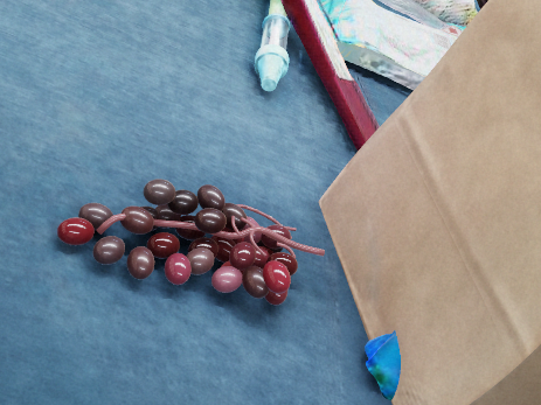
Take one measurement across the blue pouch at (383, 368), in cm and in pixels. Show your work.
Real size ≈ 4.1 cm
Opposite edges: (379, 336), (388, 398)
Apparent size = √((388 - 379)² + (398 - 336)²) = 63 px
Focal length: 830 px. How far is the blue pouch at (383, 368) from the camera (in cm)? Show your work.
Distance = focal length · real size / apparent size = 830 · 4.1 / 63 = 54.0 cm
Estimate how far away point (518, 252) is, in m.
0.481
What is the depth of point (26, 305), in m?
0.460
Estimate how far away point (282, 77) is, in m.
0.768
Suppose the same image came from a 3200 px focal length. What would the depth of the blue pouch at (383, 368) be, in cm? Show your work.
Distance = focal length · real size / apparent size = 3200 · 4.1 / 63 = 208.3 cm
